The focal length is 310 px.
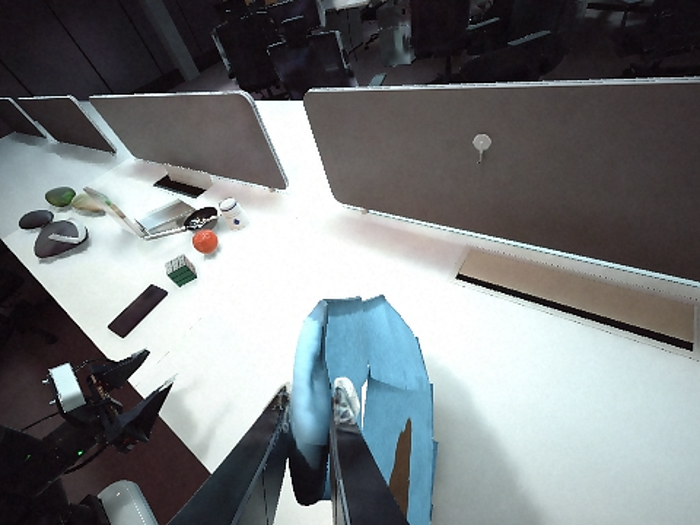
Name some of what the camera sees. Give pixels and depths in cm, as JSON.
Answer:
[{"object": "puzzle cube", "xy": [183, 273], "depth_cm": 84.6}, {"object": "bowl", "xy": [196, 220], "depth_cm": 97.1}, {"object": "thin upright slab", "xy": [121, 218], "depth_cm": 102.0}, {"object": "black phone", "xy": [139, 311], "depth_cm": 82.3}]

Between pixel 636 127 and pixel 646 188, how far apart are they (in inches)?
4.12

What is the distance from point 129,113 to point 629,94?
5.335 feet

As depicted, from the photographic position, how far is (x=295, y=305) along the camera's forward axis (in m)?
0.732

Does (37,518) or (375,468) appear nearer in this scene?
(375,468)

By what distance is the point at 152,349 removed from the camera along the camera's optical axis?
0.738 meters

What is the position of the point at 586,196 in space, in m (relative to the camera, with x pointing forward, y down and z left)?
(0.543, -0.114, -0.402)

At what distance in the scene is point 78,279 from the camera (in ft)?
3.317

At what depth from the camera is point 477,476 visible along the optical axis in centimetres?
45.3

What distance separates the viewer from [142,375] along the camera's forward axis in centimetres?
69.3

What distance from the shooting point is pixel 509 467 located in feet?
1.486

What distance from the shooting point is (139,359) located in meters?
0.510

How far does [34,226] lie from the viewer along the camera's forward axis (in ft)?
4.364

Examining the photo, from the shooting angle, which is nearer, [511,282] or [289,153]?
[511,282]

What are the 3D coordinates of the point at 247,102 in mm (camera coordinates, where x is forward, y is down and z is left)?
(830, -441, 286)

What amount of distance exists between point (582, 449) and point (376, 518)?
55.0 cm

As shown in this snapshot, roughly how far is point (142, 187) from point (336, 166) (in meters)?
1.102

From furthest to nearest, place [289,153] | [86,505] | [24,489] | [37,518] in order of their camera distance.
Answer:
[289,153], [86,505], [37,518], [24,489]
